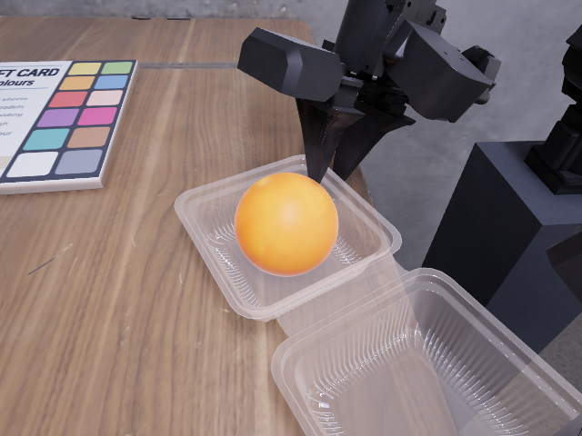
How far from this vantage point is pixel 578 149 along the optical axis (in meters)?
0.365

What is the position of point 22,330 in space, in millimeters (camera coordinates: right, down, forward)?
(-180, 75, 258)

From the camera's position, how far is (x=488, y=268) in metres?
0.440

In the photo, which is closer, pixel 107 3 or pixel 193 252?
pixel 193 252

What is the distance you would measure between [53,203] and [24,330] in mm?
132

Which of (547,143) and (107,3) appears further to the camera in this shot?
(107,3)

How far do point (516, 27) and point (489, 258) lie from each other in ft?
1.996

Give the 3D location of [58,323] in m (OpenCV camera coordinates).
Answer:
(-0.159, 0.072, 0.262)

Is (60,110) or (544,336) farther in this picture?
(544,336)

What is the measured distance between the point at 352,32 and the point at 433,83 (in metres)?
0.072

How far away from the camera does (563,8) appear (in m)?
0.769

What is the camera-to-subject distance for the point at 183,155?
16.11 inches

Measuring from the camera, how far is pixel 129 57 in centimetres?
58.9

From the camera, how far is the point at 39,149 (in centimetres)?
38.4

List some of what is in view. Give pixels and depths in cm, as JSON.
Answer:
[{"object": "orange ball", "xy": [291, 243], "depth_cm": 24.6}]

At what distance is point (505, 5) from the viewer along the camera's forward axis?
758mm

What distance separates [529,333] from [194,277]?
0.461 m

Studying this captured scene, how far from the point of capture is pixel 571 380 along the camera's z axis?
114.8 centimetres
